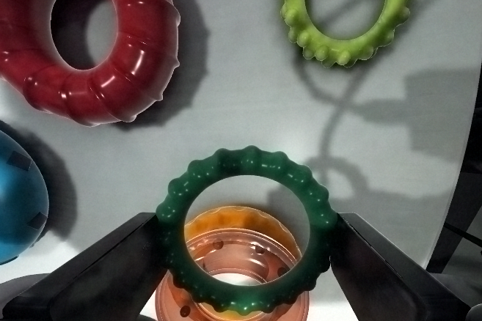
Query: How wide is the small green ring at pixel <225, 168>, for grasping purposes in centimeters? Digits only.
Result: 5.6
Query: How far is the small green ring at pixel <225, 168> from me, looking through this camera in centimeters? Digits only.
Result: 5.5
